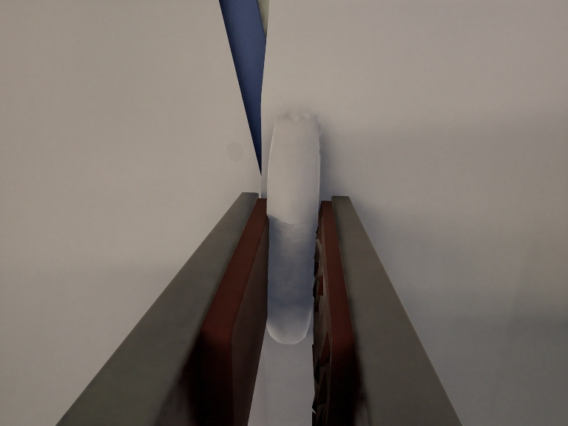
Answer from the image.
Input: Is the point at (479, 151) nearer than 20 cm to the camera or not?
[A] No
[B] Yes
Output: B
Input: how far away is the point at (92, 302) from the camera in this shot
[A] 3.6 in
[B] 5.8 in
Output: B
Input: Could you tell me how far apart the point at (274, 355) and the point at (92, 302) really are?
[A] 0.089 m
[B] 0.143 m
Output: A
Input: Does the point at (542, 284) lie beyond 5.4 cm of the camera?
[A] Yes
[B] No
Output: A
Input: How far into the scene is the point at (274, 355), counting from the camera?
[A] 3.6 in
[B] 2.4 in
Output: A
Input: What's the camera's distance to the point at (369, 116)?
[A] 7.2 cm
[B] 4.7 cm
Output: A
